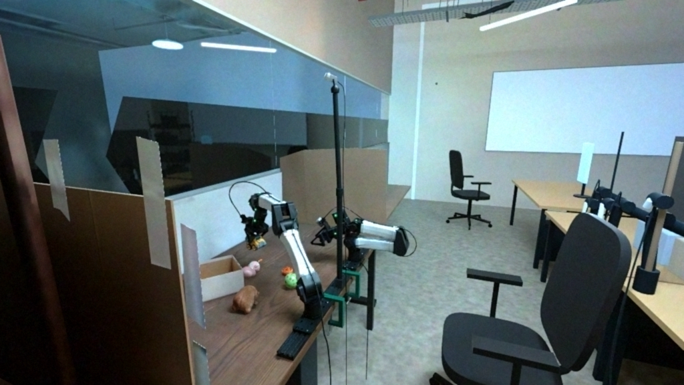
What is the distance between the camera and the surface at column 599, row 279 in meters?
Approx. 1.04 m
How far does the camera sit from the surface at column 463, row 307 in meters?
Approx. 2.48 m
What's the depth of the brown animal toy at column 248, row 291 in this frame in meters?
Approx. 1.19 m
